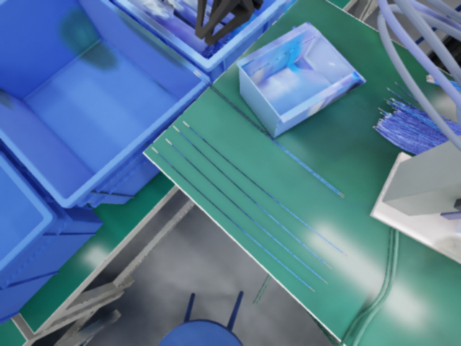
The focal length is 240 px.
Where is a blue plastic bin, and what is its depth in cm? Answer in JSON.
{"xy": [306, 65], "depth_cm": 46.7}
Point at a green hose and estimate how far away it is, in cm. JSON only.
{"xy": [356, 340], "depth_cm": 34.7}
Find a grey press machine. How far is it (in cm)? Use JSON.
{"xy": [441, 174], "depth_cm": 28.2}
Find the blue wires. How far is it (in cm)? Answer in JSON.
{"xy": [415, 148], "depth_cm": 40.8}
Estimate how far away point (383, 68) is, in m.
0.458
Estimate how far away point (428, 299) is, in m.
0.359
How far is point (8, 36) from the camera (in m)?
0.681
